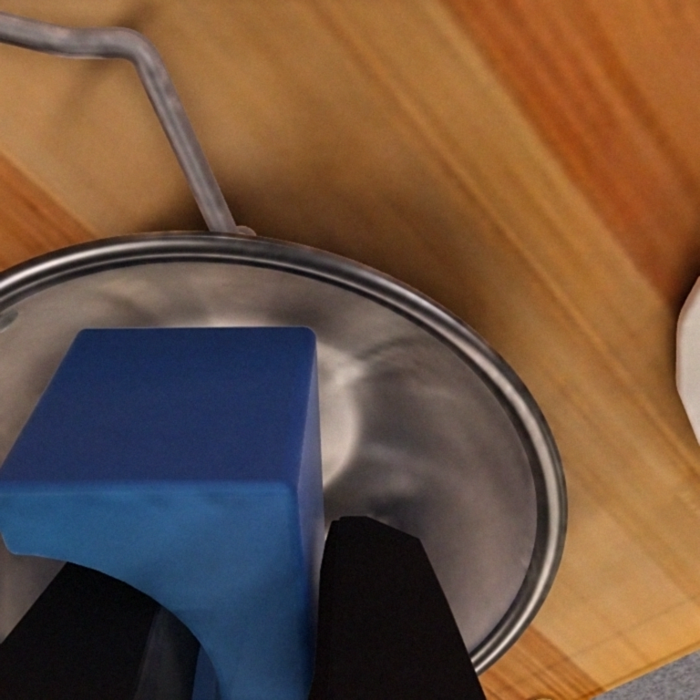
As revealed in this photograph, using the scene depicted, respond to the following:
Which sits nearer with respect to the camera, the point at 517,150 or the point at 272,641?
the point at 272,641

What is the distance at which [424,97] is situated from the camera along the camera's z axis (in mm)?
103

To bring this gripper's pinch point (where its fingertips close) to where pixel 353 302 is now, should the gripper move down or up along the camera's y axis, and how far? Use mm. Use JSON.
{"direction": "up", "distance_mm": 36}

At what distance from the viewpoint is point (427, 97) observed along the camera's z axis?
103 millimetres

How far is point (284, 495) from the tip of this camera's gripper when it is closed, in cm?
3.5

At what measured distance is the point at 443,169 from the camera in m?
0.108

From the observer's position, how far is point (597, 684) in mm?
171

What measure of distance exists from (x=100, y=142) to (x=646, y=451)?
0.347 ft

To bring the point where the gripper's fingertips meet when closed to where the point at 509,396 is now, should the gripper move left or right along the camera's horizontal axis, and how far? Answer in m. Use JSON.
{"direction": "right", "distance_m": 0.031}

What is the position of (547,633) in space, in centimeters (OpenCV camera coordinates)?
(4.3, 6.2, 16.2)

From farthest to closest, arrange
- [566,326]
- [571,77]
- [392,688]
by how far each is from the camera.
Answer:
[566,326], [571,77], [392,688]

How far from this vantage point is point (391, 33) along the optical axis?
0.322ft

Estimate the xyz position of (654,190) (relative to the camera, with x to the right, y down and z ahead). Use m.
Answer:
(0.045, -0.023, 0.109)

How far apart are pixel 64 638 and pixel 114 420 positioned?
0.022 metres

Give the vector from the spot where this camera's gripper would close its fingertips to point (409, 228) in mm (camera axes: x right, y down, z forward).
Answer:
(21, -47, 13)

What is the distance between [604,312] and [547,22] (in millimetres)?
46

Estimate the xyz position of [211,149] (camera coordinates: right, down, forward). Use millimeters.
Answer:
(-20, -29, 106)

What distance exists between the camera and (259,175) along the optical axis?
0.356 ft

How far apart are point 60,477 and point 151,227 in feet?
0.174

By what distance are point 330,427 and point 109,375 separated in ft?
0.176

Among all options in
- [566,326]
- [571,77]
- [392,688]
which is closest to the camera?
[392,688]

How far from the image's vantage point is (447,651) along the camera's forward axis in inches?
2.84

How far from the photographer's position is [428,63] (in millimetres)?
100

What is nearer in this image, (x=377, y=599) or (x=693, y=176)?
(x=377, y=599)

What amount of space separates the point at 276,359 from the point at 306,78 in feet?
0.135

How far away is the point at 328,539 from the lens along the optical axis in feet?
0.291

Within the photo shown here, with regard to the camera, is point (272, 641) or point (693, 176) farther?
point (693, 176)
